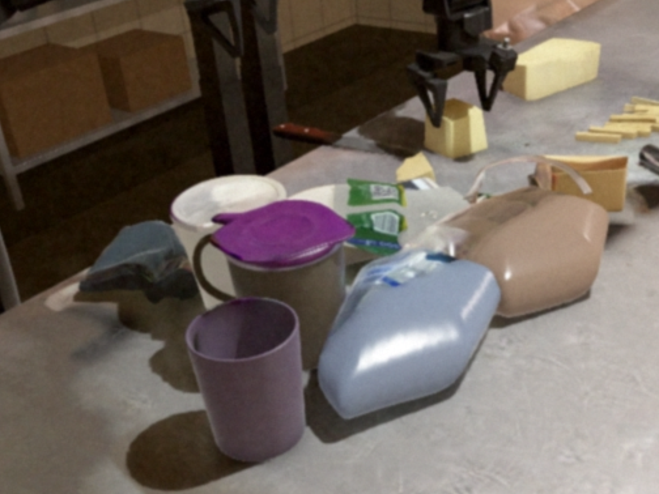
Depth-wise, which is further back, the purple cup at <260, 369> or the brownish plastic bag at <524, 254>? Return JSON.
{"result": "brownish plastic bag"}
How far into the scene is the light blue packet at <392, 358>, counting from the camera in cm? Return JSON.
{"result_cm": 78}
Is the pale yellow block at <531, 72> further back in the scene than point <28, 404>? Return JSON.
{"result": true}
